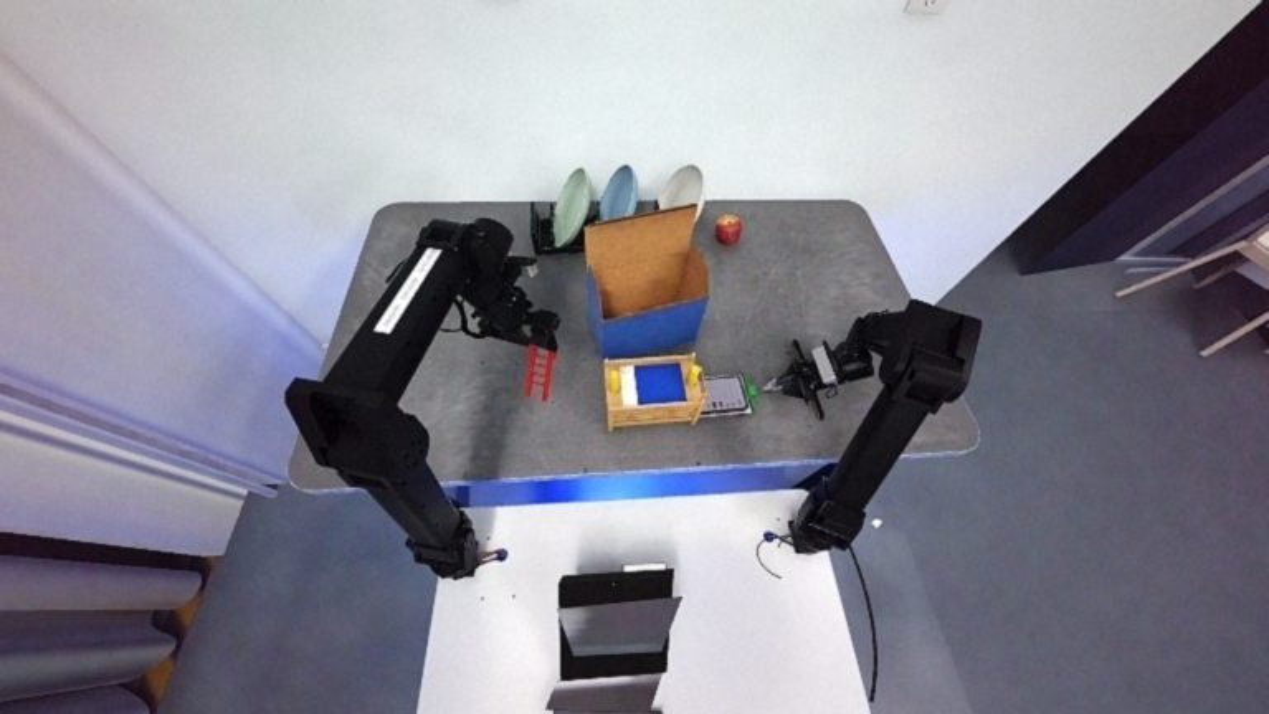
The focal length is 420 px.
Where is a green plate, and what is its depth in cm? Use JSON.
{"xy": [565, 222], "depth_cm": 108.5}
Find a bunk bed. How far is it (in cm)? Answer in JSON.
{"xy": [671, 390], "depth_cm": 79.8}
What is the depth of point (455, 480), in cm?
77.7
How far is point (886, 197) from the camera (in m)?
1.26
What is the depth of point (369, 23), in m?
0.80
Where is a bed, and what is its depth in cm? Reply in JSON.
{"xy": [671, 414], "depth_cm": 81.0}
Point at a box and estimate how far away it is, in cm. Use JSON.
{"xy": [665, 296], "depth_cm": 99.3}
